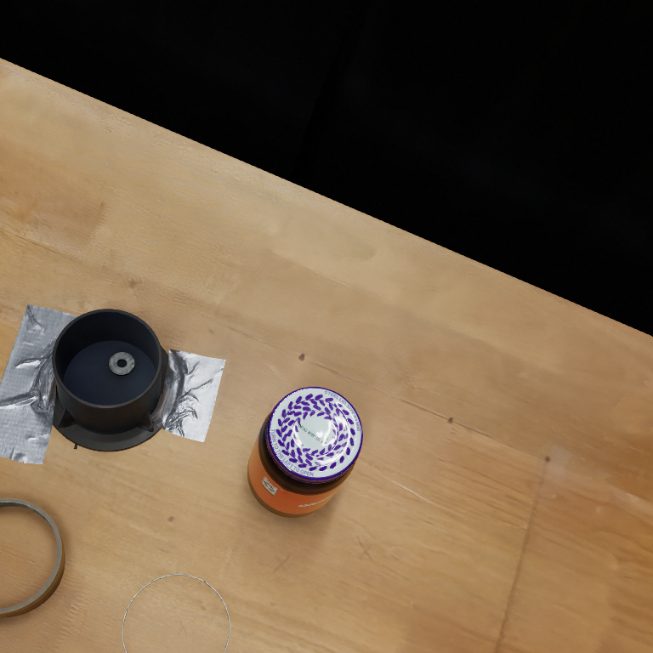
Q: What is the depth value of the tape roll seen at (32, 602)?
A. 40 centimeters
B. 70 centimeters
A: B.
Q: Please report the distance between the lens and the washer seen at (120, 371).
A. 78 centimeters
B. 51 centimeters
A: A.
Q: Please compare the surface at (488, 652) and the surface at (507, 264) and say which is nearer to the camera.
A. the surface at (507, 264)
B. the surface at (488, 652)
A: B.
